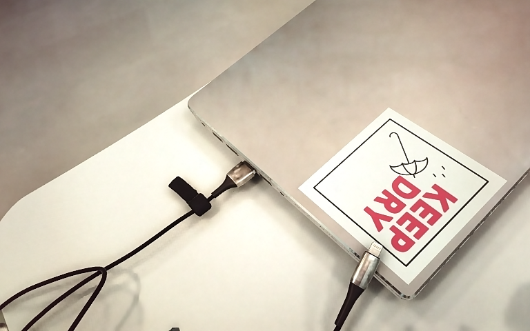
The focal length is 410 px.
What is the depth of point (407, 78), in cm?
30.4
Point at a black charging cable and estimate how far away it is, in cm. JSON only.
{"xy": [194, 201], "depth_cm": 29.3}
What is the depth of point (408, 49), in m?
0.319
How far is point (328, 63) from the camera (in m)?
0.329
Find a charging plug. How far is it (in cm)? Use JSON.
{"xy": [367, 269], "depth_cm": 23.0}
